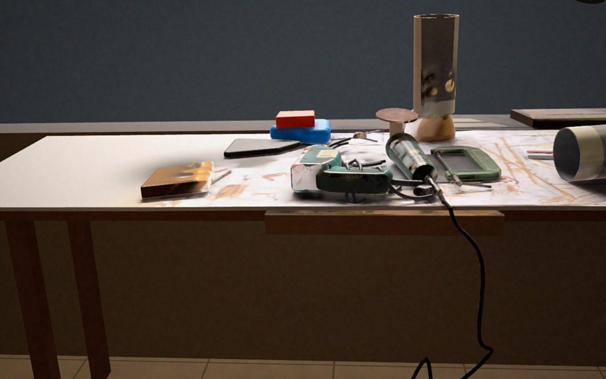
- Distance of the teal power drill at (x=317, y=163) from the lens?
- 1.31m.
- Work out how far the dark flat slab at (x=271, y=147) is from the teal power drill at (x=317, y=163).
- 0.32m.
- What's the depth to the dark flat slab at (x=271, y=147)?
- 1.61m.
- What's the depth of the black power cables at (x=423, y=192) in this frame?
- 1.27m.
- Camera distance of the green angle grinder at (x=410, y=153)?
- 1.37m.
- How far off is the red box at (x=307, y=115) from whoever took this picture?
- 1.68m.
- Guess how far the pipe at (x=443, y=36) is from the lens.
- 1.58m.
